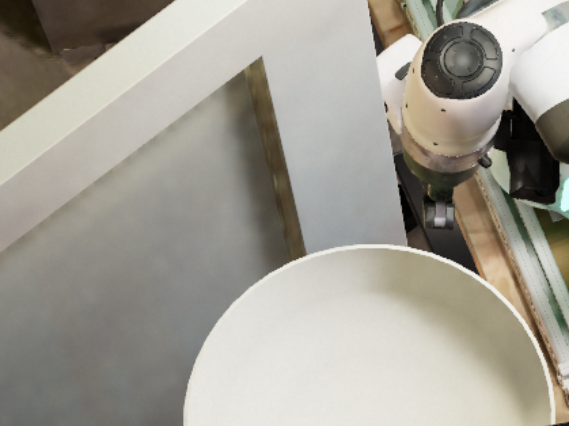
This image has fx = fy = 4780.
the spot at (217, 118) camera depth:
3.7 m
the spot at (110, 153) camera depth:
3.6 m
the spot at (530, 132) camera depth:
4.3 m
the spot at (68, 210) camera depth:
3.7 m
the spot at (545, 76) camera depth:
4.1 m
